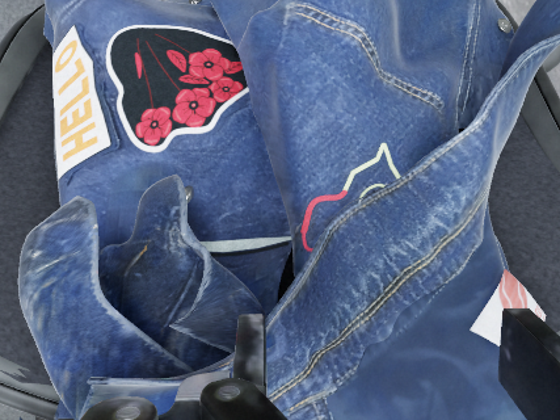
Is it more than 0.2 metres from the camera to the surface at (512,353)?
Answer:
nope
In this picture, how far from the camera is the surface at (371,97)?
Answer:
approximately 0.341 metres
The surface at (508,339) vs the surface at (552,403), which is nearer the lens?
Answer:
the surface at (552,403)
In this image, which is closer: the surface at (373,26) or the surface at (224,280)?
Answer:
the surface at (224,280)
